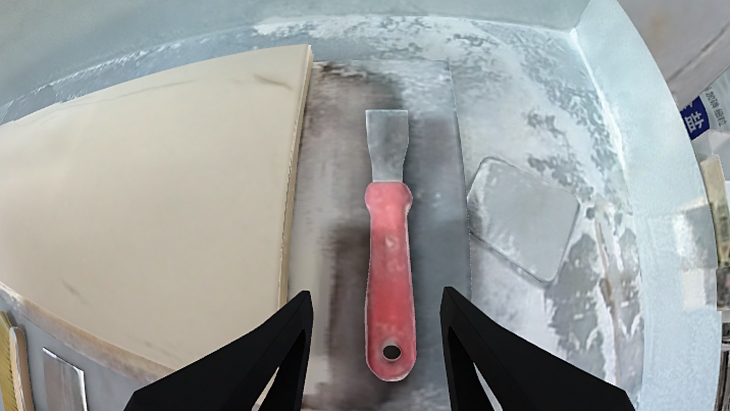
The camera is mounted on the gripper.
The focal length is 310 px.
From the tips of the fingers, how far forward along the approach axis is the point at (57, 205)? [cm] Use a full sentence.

The forward distance from the fingertips along the approach axis to the point at (57, 205) is 7.5 cm.

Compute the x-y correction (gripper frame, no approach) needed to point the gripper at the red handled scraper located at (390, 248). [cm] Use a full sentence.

To center the red handled scraper located at (390, 248) on the tool axis, the gripper moves 0.8 cm right and 1.9 cm down.

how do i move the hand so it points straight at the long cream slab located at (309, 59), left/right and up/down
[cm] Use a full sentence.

In its own frame, the gripper should go toward the long cream slab located at (309, 59) by 5.4 cm left and 8.6 cm up.

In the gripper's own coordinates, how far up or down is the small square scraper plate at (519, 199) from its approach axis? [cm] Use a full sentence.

The gripper's vertical error to the small square scraper plate at (519, 199), expressed in its own frame, is 1.6 cm down.

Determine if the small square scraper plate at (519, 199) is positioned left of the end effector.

No

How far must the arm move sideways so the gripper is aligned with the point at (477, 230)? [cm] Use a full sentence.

The lateral move that lines the hand up with the point at (477, 230) is 7.6 cm right.

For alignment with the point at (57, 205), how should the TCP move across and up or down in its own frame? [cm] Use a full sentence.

To center the point at (57, 205) on the tool axis, the gripper moves 30.7 cm left and 1.2 cm down.

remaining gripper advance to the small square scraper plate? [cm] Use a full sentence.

Projected onto the approach axis, the distance from the fingertips to the small square scraper plate comes to 12.4 cm.

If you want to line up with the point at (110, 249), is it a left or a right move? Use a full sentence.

To line up with the point at (110, 249), the gripper must shift left.

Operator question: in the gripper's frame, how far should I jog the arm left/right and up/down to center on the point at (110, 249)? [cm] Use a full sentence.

In gripper coordinates, pointing the fingers straight at the point at (110, 249) calls for a shift of 20.1 cm left and 3.1 cm down.

